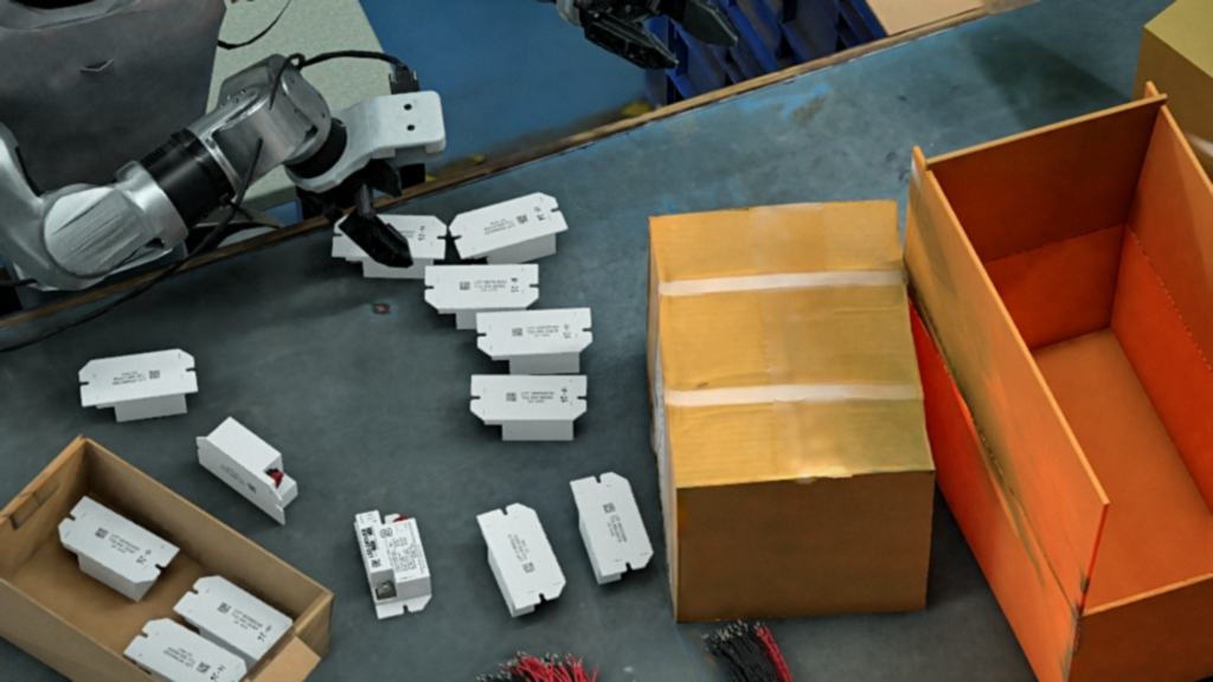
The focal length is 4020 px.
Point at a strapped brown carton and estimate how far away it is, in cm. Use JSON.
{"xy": [748, 494], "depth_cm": 268.6}
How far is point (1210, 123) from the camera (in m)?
2.849
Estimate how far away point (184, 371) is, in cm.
290.6
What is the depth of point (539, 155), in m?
3.060
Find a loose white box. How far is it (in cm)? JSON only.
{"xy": [623, 534], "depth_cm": 282.0}
